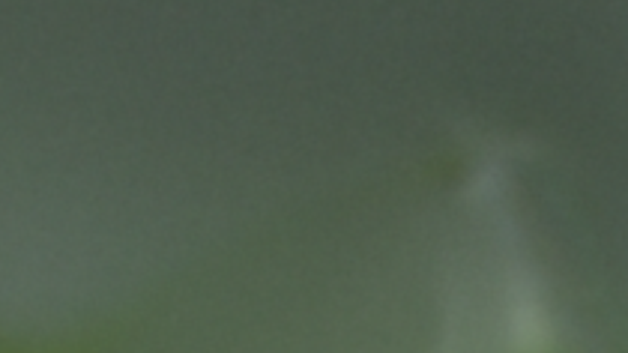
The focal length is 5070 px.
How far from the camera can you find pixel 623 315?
0.912 meters

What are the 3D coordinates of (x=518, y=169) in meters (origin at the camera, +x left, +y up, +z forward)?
(-0.036, 0.001, 0.899)

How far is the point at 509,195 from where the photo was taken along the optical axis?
900mm

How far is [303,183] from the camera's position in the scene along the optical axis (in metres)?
0.890

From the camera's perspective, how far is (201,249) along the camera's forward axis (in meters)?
0.888

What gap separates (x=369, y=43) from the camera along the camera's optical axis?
2.905ft

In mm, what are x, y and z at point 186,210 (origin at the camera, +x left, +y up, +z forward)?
(22, -6, 886)

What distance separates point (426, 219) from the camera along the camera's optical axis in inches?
35.32

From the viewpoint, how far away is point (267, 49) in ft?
2.891

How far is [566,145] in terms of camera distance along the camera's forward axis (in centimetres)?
90.0

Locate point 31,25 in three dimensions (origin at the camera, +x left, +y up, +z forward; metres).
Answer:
(0.048, 0.026, 0.870)

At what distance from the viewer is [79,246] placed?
0.883 meters
